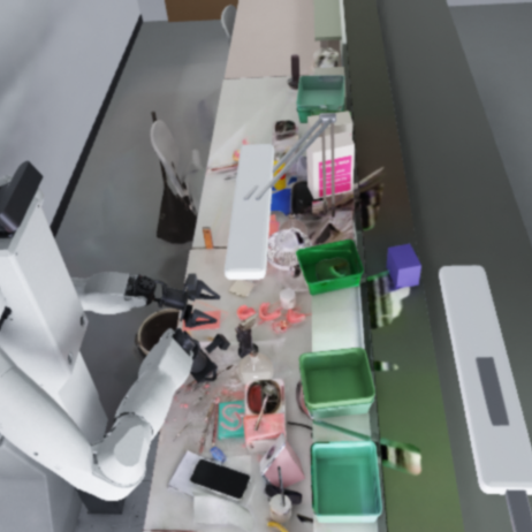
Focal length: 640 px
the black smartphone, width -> 7 cm.
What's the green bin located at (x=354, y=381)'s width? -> 17 cm.
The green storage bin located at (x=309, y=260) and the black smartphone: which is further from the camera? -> The green storage bin.
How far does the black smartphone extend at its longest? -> 15 cm.
